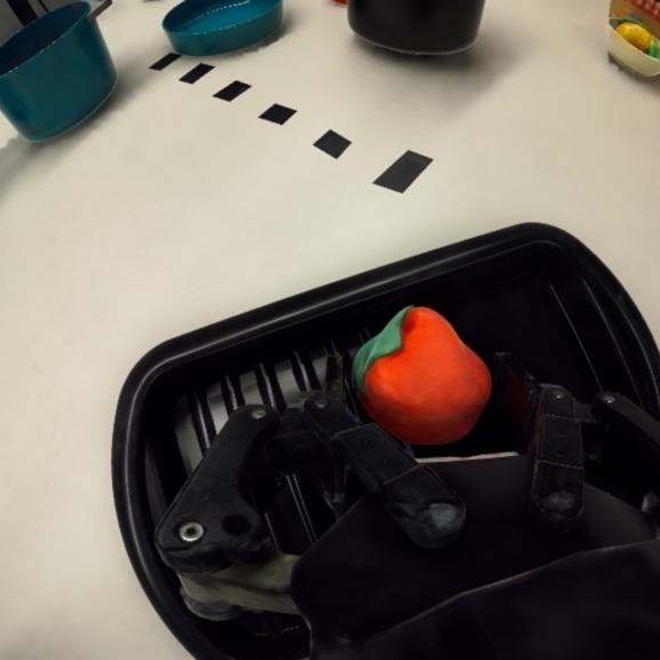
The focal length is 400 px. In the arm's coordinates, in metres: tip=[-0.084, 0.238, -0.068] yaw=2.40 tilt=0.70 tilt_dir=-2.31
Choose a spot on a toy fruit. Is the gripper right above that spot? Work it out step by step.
Toy fruit: pixel (650, 47)
Where the gripper would land: (413, 375)
Gap right in the image ~ 0.273 m
Gap up in the image ~ 0.295 m
Image right, in the arm's axes = (cos(yaw), sin(yaw)) = (cos(2.40), sin(2.40)) = (-0.737, 0.675)
Image up, in the arm's axes = (-sin(yaw), cos(yaw)) = (-0.675, -0.737)
Move = gap right * image right + gap up * image up = 0.273 * (-0.737, 0.675) + 0.295 * (-0.675, -0.737) = (-0.400, -0.033) m
Target = tip + move = (-0.084, 0.238) + (-0.400, -0.033) = (-0.484, 0.205) m
Length of the move = sqrt((-0.400)**2 + (-0.033)**2) = 0.401 m
Lined up (within 0.02 m)? 0.401 >= 0.02, so no
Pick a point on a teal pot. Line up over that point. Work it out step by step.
Teal pot: pixel (59, 91)
Where the gripper would land: (413, 375)
Gap right in the image ~ -0.244 m
Gap up in the image ~ 0.204 m
Image right, in the arm's axes = (cos(yaw), sin(yaw)) = (cos(2.40), sin(2.40)) = (-0.737, 0.675)
Image up, in the arm's axes = (-sin(yaw), cos(yaw)) = (-0.675, -0.737)
Move = gap right * image right + gap up * image up = -0.244 * (-0.737, 0.675) + 0.204 * (-0.675, -0.737) = (0.042, -0.315) m
Target = tip + move = (-0.084, 0.238) + (0.042, -0.315) = (-0.042, -0.077) m
Length of the move = sqrt(0.042**2 + (-0.315)**2) = 0.318 m
Already lined up (within 0.02 m)? 0.318 >= 0.02, so no
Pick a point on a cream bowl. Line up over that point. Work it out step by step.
Cream bowl: pixel (618, 52)
Where the gripper would land: (413, 375)
Gap right in the image ~ 0.249 m
Gap up in the image ~ 0.308 m
Image right, in the arm's axes = (cos(yaw), sin(yaw)) = (cos(2.40), sin(2.40)) = (-0.737, 0.675)
Image up, in the arm's axes = (-sin(yaw), cos(yaw)) = (-0.675, -0.737)
Move = gap right * image right + gap up * image up = 0.249 * (-0.737, 0.675) + 0.308 * (-0.675, -0.737) = (-0.391, -0.059) m
Target = tip + move = (-0.084, 0.238) + (-0.391, -0.059) = (-0.475, 0.179) m
Length of the move = sqrt((-0.391)**2 + (-0.059)**2) = 0.395 m
Already lined up (within 0.02 m)? 0.395 >= 0.02, so no
